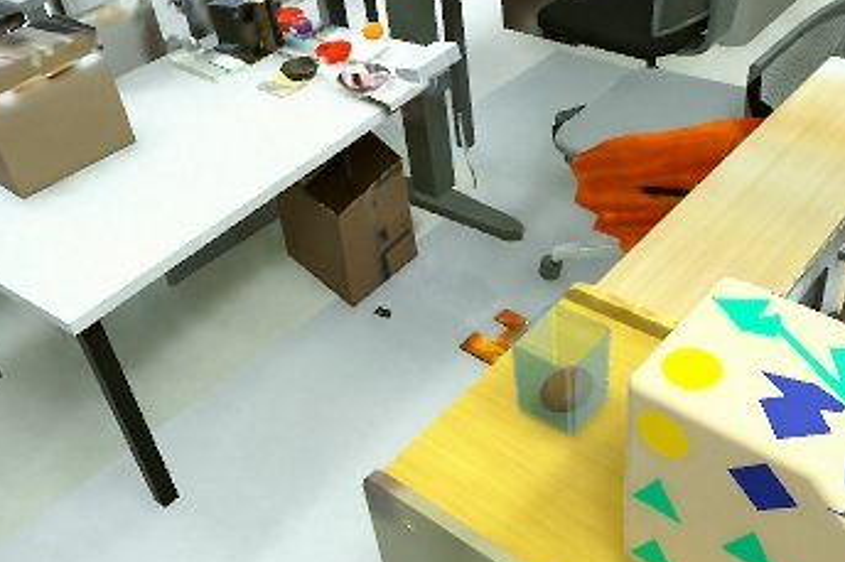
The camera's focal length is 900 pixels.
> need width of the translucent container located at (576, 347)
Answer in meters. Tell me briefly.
roughly 0.076 m
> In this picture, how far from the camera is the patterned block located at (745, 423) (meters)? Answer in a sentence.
It's roughly 0.484 m from the lens.
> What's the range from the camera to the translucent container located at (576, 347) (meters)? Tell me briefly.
Close to 0.742 m.
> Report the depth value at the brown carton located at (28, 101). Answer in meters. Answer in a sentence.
I'd say 1.856 m.
